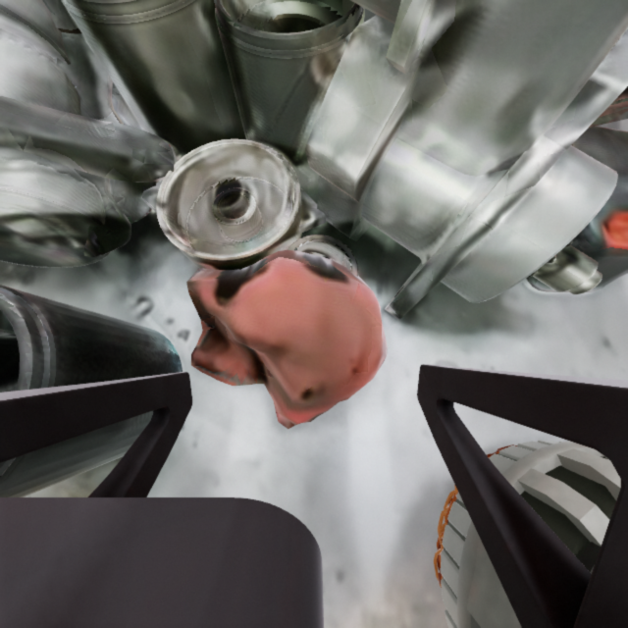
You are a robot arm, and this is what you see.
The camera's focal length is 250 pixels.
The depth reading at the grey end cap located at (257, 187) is 18.1 cm.
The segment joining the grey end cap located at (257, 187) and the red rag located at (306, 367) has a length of 14.1 cm.
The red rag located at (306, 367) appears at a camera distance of 10.9 cm.
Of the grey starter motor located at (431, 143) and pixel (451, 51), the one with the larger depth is the grey starter motor located at (431, 143).
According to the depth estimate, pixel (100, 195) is 13.8 cm from the camera.
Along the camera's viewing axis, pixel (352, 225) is 15.0 cm out.
